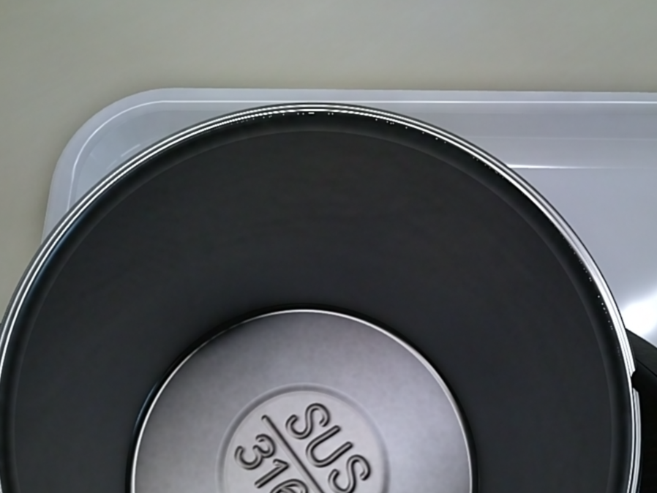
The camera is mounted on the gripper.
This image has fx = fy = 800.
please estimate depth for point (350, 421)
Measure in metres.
0.177 meters.

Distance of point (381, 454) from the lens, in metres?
0.174 meters.

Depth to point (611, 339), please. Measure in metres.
0.107 meters.

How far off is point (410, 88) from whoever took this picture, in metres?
0.236 meters.

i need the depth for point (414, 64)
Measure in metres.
0.239 meters.

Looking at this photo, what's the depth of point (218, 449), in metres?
0.173 meters.

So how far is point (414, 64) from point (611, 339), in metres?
0.148 meters.

